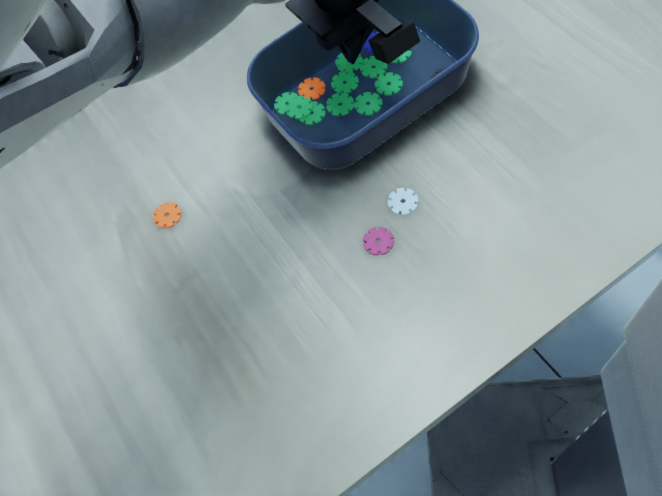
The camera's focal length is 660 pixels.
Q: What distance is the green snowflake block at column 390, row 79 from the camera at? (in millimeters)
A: 783 millimetres
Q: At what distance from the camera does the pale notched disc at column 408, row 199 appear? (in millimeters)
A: 710 millimetres
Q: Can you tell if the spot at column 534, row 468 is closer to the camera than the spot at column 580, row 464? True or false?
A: false
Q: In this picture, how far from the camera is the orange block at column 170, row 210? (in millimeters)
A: 747 millimetres
